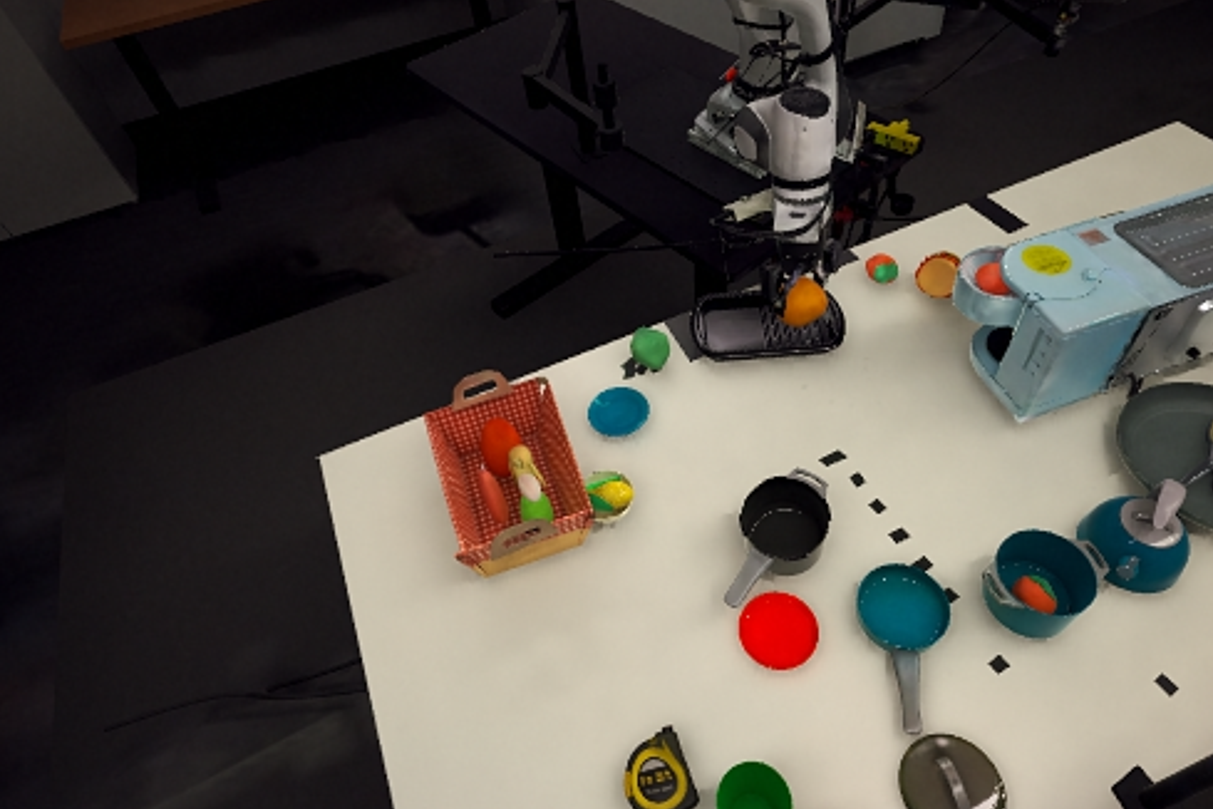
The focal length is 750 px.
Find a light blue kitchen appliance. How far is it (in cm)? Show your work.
Position in the image: (1077, 279)
Endpoints: (1124, 211), (1176, 367)
Size in pixels = √((1176 − 1124)² + (367 − 211)²) = 164 px
Physical size ≈ 24.3 cm
Depth = focal length × physical size / size in pixels = 750 × 24.3 / 164 = 111.1 cm
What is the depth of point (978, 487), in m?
1.07
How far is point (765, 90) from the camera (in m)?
1.41
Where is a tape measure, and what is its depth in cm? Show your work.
Position in the image: (656, 777)
Endpoints: (625, 790), (689, 767)
Size in pixels = √((689 − 625)² + (790 − 767)²) = 68 px
Physical size ≈ 7.4 cm
Depth = focal length × physical size / size in pixels = 750 × 7.4 / 68 = 81.6 cm
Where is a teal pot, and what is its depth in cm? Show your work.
Position in the image: (1070, 586)
Endpoints: (999, 620), (1079, 540)
Size in pixels = √((1079 − 999)² + (620 − 540)²) = 113 px
Physical size ≈ 13.7 cm
Depth = focal length × physical size / size in pixels = 750 × 13.7 / 113 = 90.9 cm
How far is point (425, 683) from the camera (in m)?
0.95
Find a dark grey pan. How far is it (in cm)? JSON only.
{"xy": [1179, 440], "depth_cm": 109.6}
